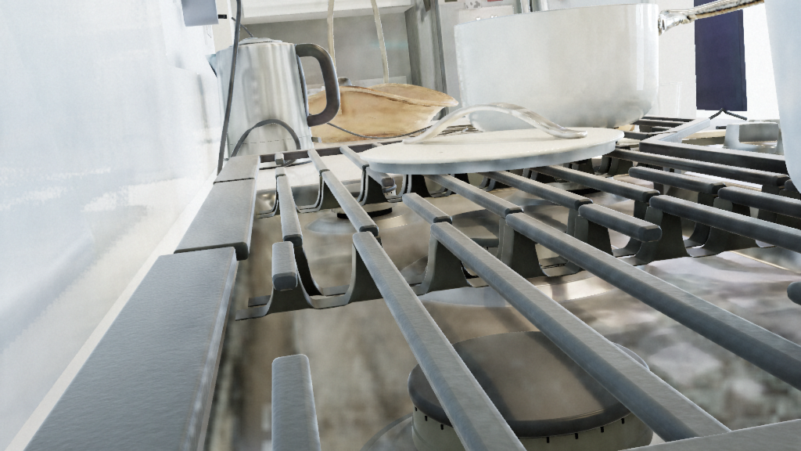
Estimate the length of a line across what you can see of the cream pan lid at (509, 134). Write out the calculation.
Physical span: about 18.6 cm
Opposite edges: (377, 146), (603, 127)
Span in the image = sqrt((603 - 377)^2 + (146 - 127)^2) = 227 px
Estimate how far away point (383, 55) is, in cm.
174.4
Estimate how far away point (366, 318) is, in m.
0.429
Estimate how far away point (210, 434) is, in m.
0.238
